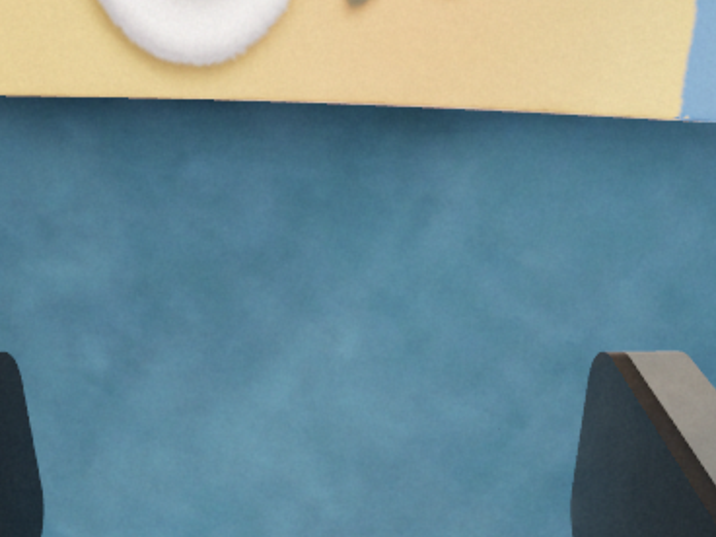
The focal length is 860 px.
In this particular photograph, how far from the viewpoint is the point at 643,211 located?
13.9 centimetres

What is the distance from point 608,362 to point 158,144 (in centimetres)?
8.3

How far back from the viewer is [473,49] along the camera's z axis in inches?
4.29

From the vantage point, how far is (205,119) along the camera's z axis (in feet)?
0.431

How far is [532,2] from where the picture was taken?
0.107 meters

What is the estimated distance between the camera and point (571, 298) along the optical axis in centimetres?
14.4

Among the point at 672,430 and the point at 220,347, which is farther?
the point at 220,347

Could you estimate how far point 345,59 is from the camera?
109 millimetres

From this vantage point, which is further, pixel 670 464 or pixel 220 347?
pixel 220 347

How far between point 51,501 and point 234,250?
6.2 cm

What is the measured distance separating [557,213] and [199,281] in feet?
0.192

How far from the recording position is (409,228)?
139 mm

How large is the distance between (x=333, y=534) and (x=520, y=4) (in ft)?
0.333

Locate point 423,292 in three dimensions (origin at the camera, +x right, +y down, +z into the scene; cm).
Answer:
(1.1, 0.4, 14.3)

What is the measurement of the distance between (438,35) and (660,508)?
0.219 ft

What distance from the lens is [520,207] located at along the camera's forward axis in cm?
13.8

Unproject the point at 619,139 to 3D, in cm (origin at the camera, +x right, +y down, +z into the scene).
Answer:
(4.0, -2.0, 13.4)

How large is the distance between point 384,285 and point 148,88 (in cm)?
5.1

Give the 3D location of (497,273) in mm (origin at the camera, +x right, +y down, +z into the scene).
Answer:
(23, 1, 142)

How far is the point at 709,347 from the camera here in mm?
149
